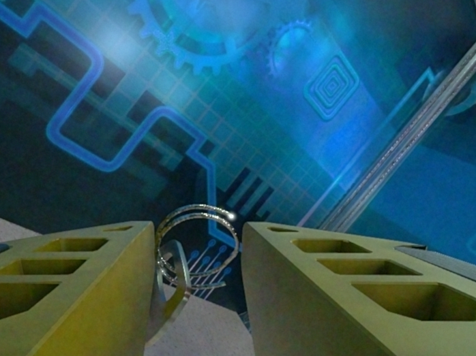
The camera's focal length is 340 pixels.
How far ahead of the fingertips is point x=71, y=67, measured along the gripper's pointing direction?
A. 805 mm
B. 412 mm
B
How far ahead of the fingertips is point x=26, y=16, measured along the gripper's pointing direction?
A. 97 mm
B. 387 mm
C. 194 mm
B
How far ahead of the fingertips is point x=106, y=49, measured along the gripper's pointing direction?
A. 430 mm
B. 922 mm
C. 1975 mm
A
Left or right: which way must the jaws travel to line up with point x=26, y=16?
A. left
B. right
A
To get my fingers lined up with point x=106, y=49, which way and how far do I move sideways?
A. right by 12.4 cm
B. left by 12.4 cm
B
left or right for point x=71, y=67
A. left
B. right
A
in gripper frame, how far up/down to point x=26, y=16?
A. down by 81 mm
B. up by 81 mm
B
